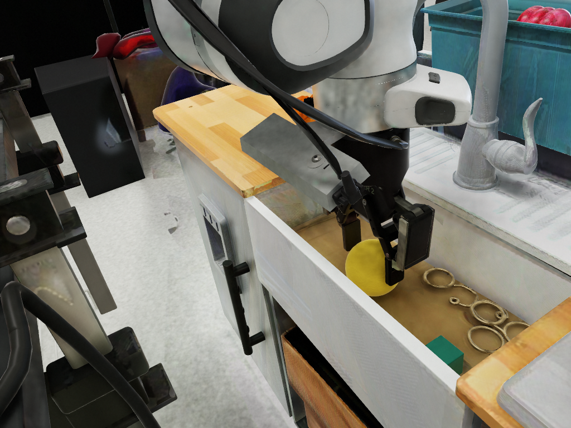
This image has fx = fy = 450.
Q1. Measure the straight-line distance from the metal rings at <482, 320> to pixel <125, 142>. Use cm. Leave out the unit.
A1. 161.3

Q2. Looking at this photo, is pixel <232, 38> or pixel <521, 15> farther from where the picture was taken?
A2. pixel <521, 15>

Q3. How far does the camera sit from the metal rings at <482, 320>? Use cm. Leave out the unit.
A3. 44.5

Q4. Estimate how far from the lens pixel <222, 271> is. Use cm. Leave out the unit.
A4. 81.8

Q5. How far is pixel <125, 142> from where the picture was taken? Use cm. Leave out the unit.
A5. 176.8

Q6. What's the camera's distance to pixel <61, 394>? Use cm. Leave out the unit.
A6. 19.4

